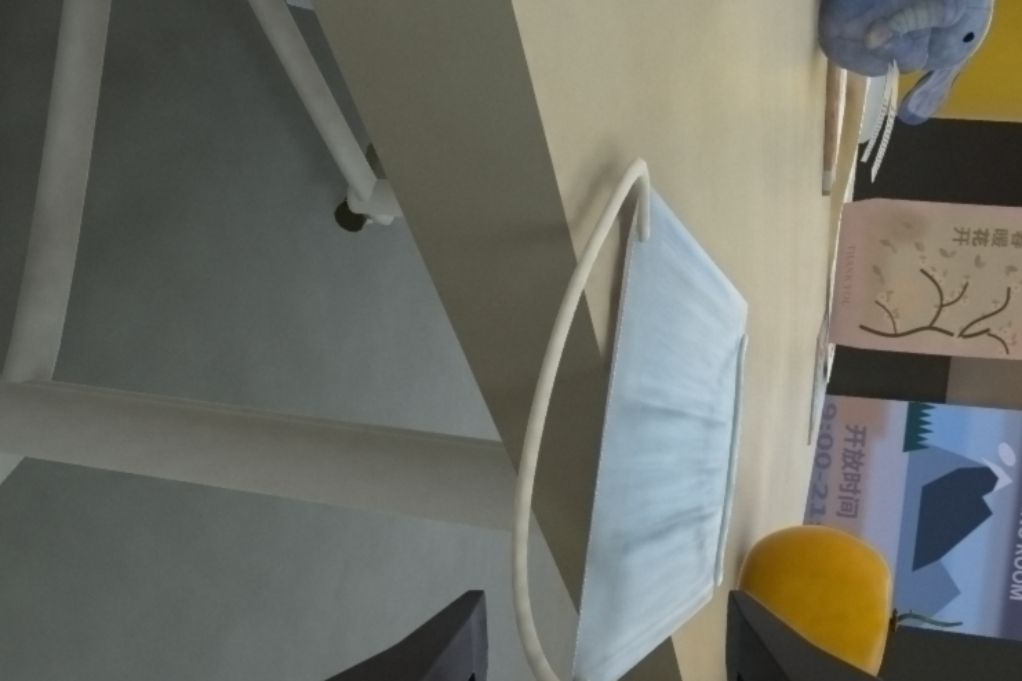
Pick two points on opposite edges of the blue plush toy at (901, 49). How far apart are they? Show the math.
Actual size ≈ 8.0 cm
Edges: (818, 41), (970, 56)
Apparent size = √((970 − 818)² + (56 − 41)²) = 153 px
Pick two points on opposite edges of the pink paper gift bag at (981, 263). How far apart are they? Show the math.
Actual size ≈ 14.9 cm
Edges: (976, 356), (985, 205)
Apparent size = √((985 − 976)² + (356 − 205)²) = 151 px
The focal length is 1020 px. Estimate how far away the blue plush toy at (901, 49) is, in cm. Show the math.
Distance from the camera = focal length × actual size ÷ apparent size = 1020 × 8.0 ÷ 153 = 53.3 cm
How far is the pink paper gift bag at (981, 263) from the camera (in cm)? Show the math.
Distance from the camera = focal length × actual size ÷ apparent size = 1020 × 14.9 ÷ 151 = 100.6 cm
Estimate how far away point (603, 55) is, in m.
0.150
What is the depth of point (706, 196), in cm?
25.2
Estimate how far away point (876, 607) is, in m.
0.402
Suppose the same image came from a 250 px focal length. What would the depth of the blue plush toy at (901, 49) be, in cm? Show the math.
Distance from the camera = focal length × actual size ÷ apparent size = 250 × 8.0 ÷ 153 = 13.1 cm
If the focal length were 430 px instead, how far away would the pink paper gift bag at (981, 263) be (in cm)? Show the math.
Distance from the camera = focal length × actual size ÷ apparent size = 430 × 14.9 ÷ 151 = 42.4 cm
